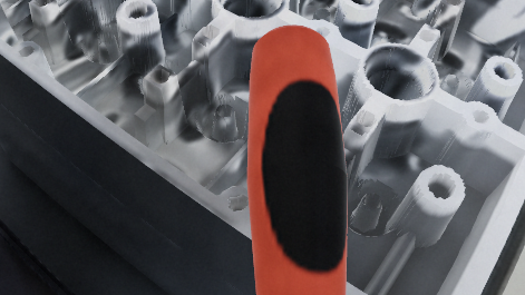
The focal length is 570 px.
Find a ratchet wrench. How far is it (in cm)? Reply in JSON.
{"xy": [301, 79], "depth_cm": 8.5}
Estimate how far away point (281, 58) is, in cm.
8.8
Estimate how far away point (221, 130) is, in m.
0.298
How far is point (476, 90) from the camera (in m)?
0.288
